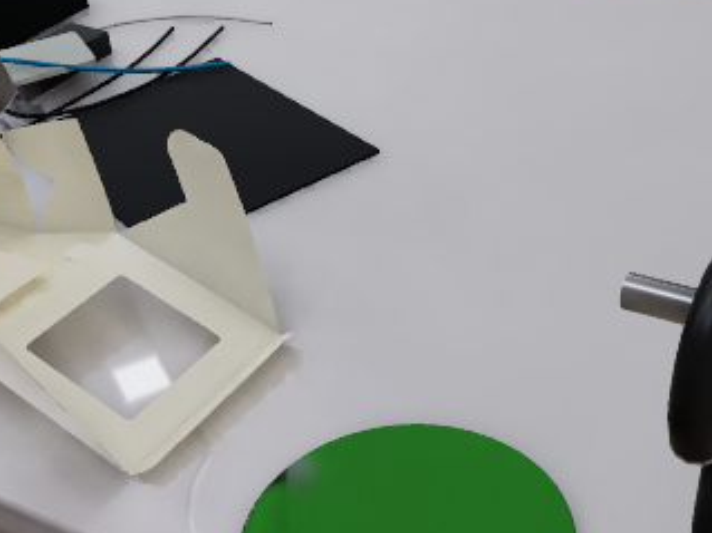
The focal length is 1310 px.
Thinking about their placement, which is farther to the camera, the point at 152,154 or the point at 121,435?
the point at 152,154

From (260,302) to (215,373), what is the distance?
0.175 ft

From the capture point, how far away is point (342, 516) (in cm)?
63.1

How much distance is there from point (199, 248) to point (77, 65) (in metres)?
0.325

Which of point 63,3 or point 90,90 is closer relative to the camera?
point 90,90

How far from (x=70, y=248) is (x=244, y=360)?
13.8 centimetres

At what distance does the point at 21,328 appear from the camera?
724mm

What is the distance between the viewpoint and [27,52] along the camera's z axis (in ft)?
3.465

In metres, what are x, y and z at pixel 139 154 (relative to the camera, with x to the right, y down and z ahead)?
(-0.156, -0.081, 0.945)

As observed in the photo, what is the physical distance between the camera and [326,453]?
667 millimetres

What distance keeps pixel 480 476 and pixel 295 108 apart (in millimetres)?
418

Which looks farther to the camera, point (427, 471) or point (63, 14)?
point (63, 14)

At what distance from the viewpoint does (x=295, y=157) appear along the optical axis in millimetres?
921

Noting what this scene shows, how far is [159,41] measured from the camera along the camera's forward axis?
1105 millimetres

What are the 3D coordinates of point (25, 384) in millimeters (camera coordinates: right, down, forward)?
(-164, 59, 656)

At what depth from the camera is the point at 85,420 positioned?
0.690 m

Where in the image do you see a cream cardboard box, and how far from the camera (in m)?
[164, 306], 0.753 m

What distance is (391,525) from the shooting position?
623 millimetres
